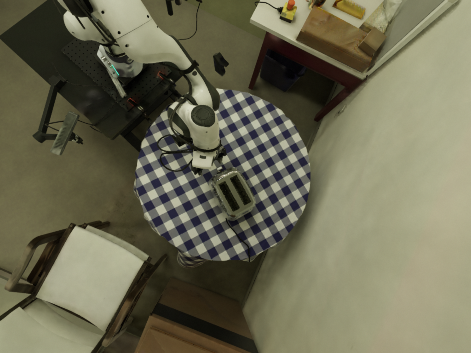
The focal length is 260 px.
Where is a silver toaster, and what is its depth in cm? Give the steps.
Pixel: (232, 190)
Edges: (217, 167), (244, 214)
Apparent size = sqrt((244 - 217)^2 + (214 - 167)^2) = 54 px
True size ≈ 25.0 cm
Distance = focal length * true size / apparent size = 260 * 25.0 / 54 = 120.4 cm
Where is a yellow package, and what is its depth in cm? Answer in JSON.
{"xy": [355, 7], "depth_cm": 159.0}
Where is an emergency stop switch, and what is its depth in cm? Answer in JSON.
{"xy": [286, 13], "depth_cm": 148.9}
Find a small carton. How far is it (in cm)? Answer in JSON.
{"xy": [376, 38], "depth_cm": 144.0}
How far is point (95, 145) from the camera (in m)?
2.041
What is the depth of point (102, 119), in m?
1.272
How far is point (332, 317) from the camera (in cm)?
87.5
